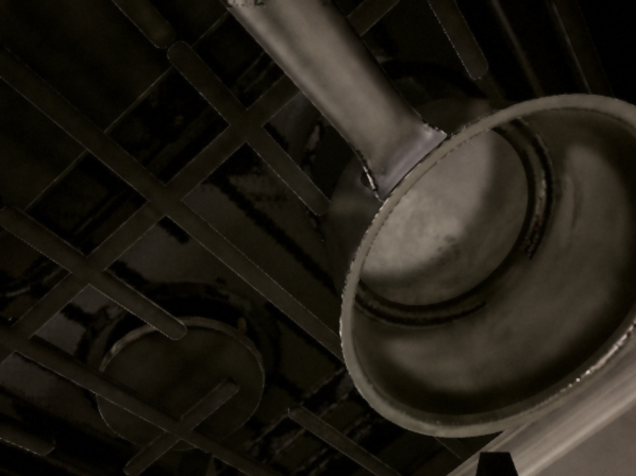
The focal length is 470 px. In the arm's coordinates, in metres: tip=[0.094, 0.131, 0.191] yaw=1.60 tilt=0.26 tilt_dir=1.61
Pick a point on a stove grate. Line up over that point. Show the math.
Stove grate: pixel (74, 369)
Spot straight below the gripper: (258, 192)
Error right in the image: about -0.106 m
Error up in the image: about -0.062 m
Image right, in the arm's axes = (cos(yaw), sin(yaw)) = (cos(1.60), sin(1.60)) = (-0.029, 1.000)
Image up, in the arm's axes = (-sin(yaw), cos(yaw)) = (-1.000, -0.029)
Move = error right * image right + error up * image up = -0.106 * (-0.029, 1.000) + (-0.062) * (-1.000, -0.029) = (0.065, -0.104) m
Goal = tip + move = (0.094, 0.131) + (0.065, -0.104) = (0.159, 0.027) m
Length of the move = sqrt(0.065^2 + (-0.104)^2) = 0.123 m
Lined up already (within 0.02 m)? 0.123 >= 0.02, so no
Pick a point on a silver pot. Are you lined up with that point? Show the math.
Silver pot: pixel (498, 283)
Spot straight below the gripper: (258, 192)
Error right in the image: about 0.133 m
Error up in the image: about -0.046 m
Image right, in the arm's axes = (cos(yaw), sin(yaw)) = (cos(1.60), sin(1.60)) = (-0.029, 1.000)
Image up, in the arm's axes = (-sin(yaw), cos(yaw)) = (-1.000, -0.029)
Move = error right * image right + error up * image up = 0.133 * (-0.029, 1.000) + (-0.046) * (-1.000, -0.029) = (0.042, 0.134) m
Goal = tip + move = (0.094, 0.131) + (0.042, 0.134) = (0.136, 0.265) m
Length of the move = sqrt(0.042^2 + 0.134^2) = 0.140 m
Lined up (within 0.02 m)? 0.140 >= 0.02, so no
